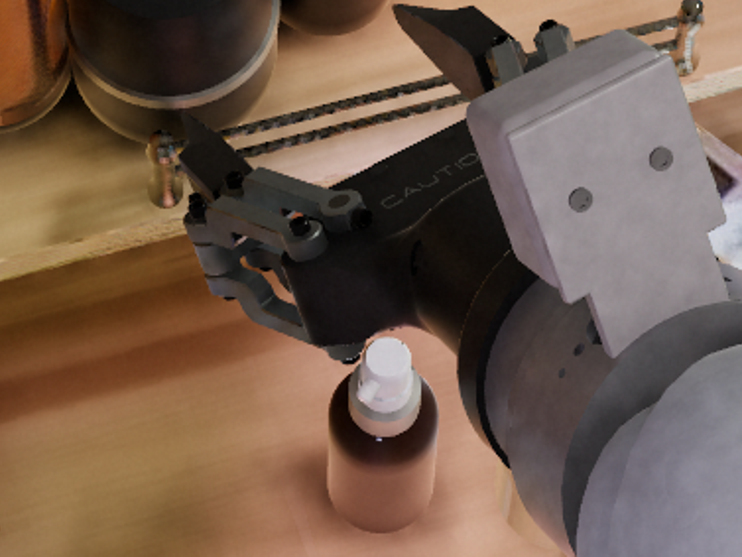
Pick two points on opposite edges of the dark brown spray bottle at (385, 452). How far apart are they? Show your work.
Physical size ≈ 3.3 cm
Edge pixels: (329, 452), (436, 452)
Size in pixels = 436 - 329 = 107 px
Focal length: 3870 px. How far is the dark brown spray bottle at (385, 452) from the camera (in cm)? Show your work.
Distance from the camera = focal length · physical size / size in pixels = 3870 · 3.3 / 107 = 119.4 cm
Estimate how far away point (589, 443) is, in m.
0.837
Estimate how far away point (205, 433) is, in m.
1.239
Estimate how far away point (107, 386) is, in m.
1.245
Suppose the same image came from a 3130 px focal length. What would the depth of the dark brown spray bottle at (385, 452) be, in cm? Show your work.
Distance from the camera = focal length · physical size / size in pixels = 3130 · 3.3 / 107 = 96.5 cm
